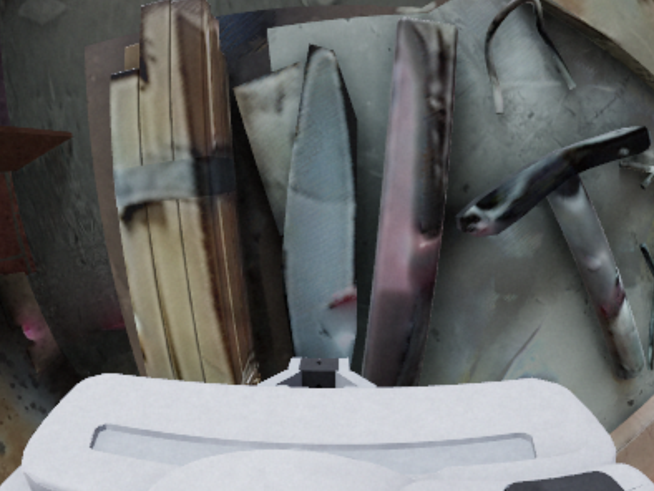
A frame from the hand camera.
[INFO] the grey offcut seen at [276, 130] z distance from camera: 20 centimetres.
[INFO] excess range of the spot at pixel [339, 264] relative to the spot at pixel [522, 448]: 10 centimetres.
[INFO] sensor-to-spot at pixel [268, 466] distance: 7 centimetres.
